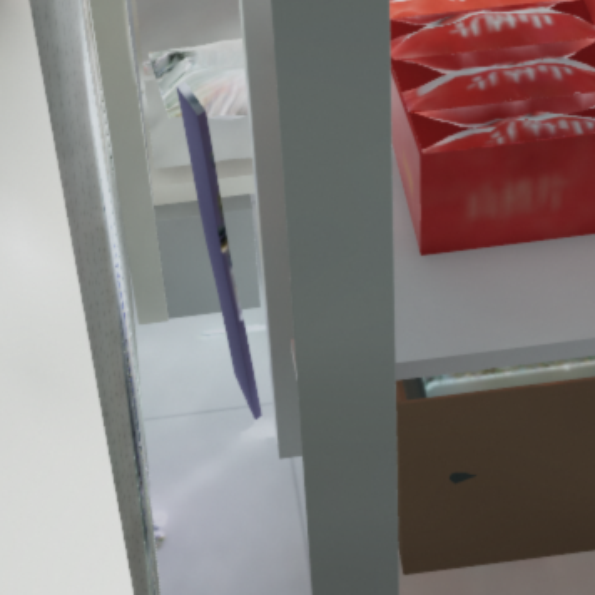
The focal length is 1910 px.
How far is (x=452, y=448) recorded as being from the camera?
152.0 cm

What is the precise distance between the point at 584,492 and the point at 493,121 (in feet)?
1.15

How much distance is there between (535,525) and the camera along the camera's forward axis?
158.6cm

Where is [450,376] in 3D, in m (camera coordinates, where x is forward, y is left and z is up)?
(1.596, -0.126, -0.065)

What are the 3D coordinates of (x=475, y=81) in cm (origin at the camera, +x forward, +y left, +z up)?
(137.6, -12.8, 15.6)

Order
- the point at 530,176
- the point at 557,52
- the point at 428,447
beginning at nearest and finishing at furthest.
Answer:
the point at 530,176, the point at 557,52, the point at 428,447

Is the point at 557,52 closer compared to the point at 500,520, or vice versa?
the point at 557,52

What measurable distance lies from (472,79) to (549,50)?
0.252 ft

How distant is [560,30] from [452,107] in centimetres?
12.1

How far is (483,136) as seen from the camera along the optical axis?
133.6 centimetres

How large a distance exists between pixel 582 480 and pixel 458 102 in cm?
36.2

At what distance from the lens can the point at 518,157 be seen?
1.29m

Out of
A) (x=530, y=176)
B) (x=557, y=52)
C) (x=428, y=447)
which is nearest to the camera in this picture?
(x=530, y=176)

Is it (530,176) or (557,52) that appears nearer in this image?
(530,176)

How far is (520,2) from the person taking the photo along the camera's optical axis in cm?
145.3

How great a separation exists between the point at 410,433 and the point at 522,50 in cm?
31.2

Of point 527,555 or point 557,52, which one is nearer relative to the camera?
point 557,52

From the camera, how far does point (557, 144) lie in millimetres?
1283

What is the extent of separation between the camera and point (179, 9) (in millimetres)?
2099

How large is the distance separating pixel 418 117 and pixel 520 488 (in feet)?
1.06

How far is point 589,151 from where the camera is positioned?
1.29 metres

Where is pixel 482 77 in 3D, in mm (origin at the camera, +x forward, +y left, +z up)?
(1377, -133, 158)

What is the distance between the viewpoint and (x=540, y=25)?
141.8 cm
